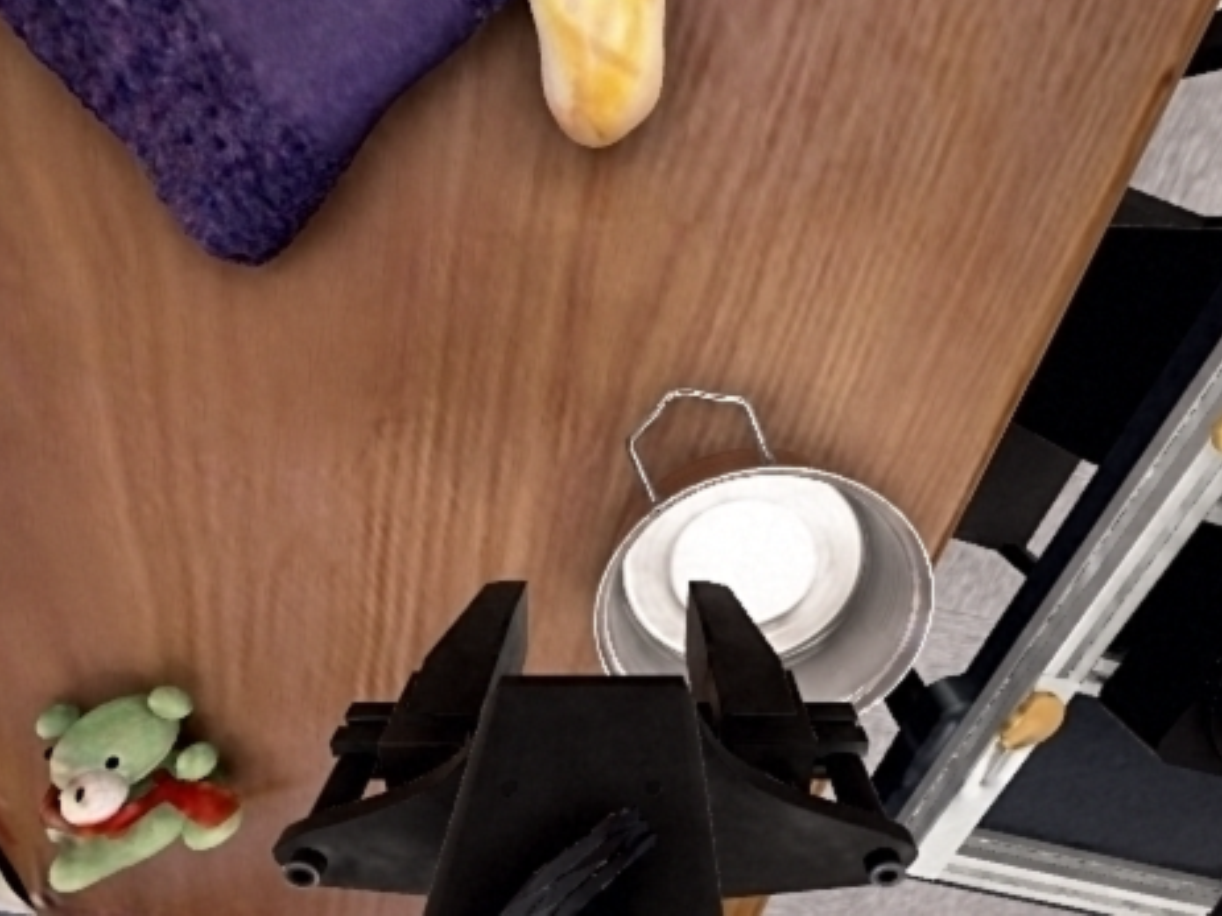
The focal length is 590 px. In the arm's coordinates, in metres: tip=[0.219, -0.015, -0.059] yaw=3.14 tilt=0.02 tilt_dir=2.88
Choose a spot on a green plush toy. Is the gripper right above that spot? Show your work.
Green plush toy: pixel (133, 817)
Spot straight below the gripper: (608, 576)
Offset right in the picture ≈ -0.158 m
Offset up in the picture ≈ -0.089 m
Picture right, in the arm's axes = (cos(yaw), sin(yaw)) = (cos(3.14), sin(3.14)) = (-1.000, 0.002)
Picture up, in the arm's axes = (-sin(yaw), cos(yaw)) = (-0.002, -1.000)
Move = offset right × picture right + offset up × picture up = -0.158 × (-1.000, 0.002) + (-0.089) × (-0.002, -1.000) = (0.158, 0.089) m
Goal = tip + move = (0.219, -0.015) + (0.158, 0.089) = (0.377, 0.074) m
Length of the move = √(0.158² + 0.089²) = 0.181 m
Lined up (within 0.02 m)? 0.181 ≥ 0.02, so no
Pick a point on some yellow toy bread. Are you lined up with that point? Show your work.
Yellow toy bread: pixel (597, 106)
Spot straight below the gripper: (608, 576)
Offset right in the picture ≈ -0.001 m
Offset up in the picture ≈ 0.119 m
Picture right, in the arm's axes = (cos(yaw), sin(yaw)) = (cos(3.14), sin(3.14)) = (-1.000, 0.002)
Picture up, in the arm's axes = (-sin(yaw), cos(yaw)) = (-0.002, -1.000)
Move = offset right × picture right + offset up × picture up = -0.001 × (-1.000, 0.002) + 0.119 × (-0.002, -1.000) = (0.001, -0.119) m
Goal = tip + move = (0.219, -0.015) + (0.001, -0.119) = (0.220, -0.134) m
Length of the move = √(0.001² + (-0.119)²) = 0.119 m
Lined up (within 0.02 m)? 0.119 ≥ 0.02, so no
